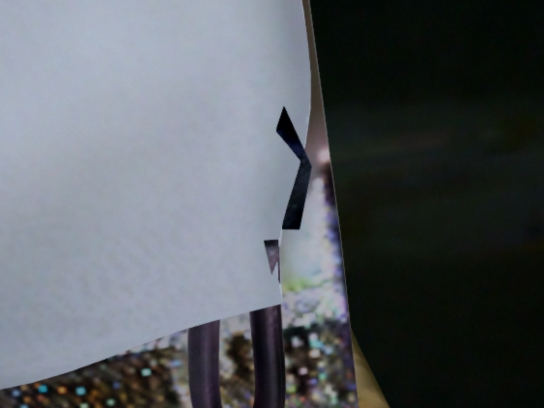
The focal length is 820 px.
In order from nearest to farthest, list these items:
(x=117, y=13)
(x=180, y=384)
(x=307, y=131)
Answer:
(x=117, y=13), (x=307, y=131), (x=180, y=384)

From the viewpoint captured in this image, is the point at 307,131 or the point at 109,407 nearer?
the point at 307,131

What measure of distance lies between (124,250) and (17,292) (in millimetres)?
30

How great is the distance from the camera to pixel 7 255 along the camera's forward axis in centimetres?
21.2

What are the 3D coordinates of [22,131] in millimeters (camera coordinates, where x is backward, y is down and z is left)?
(-204, -18, 63)

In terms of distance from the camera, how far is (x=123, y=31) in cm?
20.1

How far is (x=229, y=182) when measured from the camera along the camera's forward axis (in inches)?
8.51

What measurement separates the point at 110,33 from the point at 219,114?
0.112 feet

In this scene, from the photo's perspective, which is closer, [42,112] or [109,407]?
[42,112]

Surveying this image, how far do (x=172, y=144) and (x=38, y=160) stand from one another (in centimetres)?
3.4

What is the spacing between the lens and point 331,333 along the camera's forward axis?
0.786 feet

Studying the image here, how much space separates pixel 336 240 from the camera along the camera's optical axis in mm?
231

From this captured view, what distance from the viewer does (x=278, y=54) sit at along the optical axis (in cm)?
21.0

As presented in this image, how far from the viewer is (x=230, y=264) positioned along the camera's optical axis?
220 millimetres

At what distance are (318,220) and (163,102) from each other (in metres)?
0.055

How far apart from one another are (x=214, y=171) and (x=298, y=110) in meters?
0.027

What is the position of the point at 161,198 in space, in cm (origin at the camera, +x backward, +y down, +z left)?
(-21.4, -0.1, 2.9)

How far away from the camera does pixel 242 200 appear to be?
218 mm

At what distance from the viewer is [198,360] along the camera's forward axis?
0.757 feet

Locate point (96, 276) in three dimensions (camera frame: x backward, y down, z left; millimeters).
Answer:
(-217, 19, 47)

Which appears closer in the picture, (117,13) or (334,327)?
(117,13)

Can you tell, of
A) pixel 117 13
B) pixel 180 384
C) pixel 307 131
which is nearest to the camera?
pixel 117 13
